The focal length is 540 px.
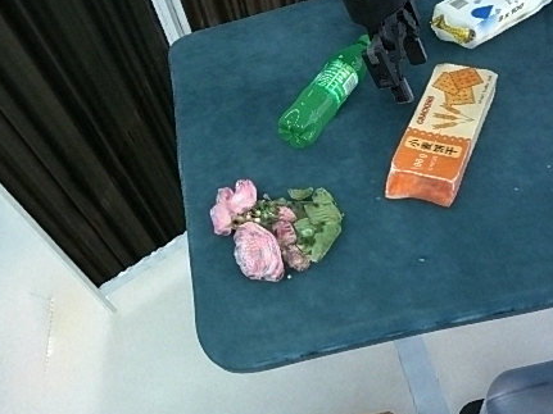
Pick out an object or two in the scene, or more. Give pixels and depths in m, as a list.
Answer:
- pink flowers (267, 251): 0.666 m
- cracker box (430, 132): 0.751 m
- green plastic bottle (300, 127): 0.790 m

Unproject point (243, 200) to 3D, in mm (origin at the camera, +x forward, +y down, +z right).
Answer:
(720, -9, -45)

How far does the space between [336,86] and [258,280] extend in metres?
0.328

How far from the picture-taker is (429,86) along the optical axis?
2.627 ft

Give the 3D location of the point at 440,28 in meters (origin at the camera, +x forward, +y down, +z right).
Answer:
(0.892, -0.295, 0.270)

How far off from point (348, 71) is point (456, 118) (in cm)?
18.6

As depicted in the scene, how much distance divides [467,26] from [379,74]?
0.986 feet

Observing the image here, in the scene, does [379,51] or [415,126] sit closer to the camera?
[379,51]

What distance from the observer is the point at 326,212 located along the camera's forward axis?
707 mm

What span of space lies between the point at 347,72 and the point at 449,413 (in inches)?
32.71

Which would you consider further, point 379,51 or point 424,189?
point 424,189

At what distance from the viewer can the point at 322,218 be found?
2.298 ft

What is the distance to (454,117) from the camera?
759 mm

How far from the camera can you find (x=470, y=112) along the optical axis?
75.9 centimetres

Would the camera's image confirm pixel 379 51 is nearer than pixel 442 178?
Yes

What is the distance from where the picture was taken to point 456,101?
77.8 cm

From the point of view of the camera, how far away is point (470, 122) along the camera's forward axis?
746 mm

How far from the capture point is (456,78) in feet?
2.639
